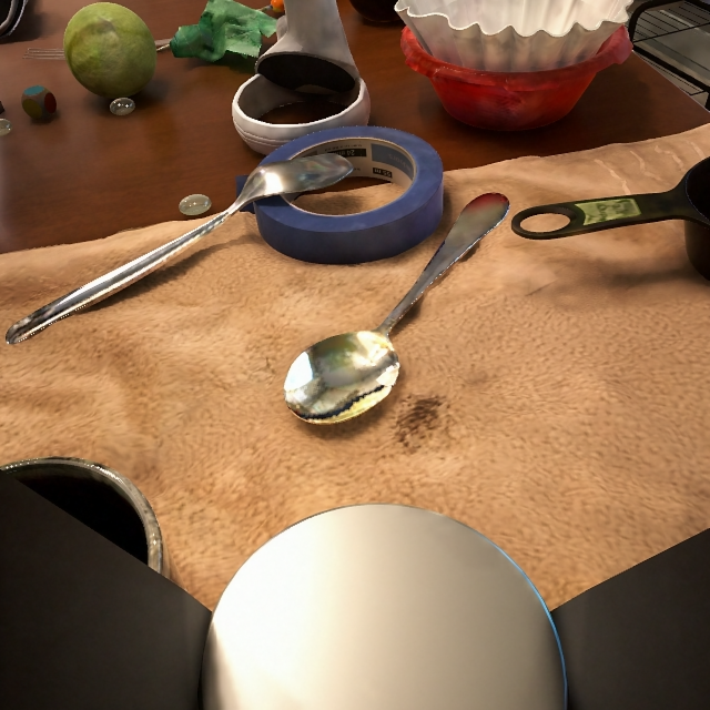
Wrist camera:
**Question:** Okay, the metal spoon at x=276, y=175 versus the spot at x=657, y=439: which one's closer to the camera?
**Answer:** the spot at x=657, y=439

**Question:** What depth would a depth sensor at the camera report for the spot at x=534, y=146?
**Answer:** 45.8 cm

**Question:** Distance from camera: which is greater, the red bowl at x=501, y=102 or the green crumpled cloth at x=234, y=38?
**Answer:** the green crumpled cloth

**Question:** How far away from the viewer does the blue tape roll at x=416, y=160 sit?
**Answer:** 40.5 cm

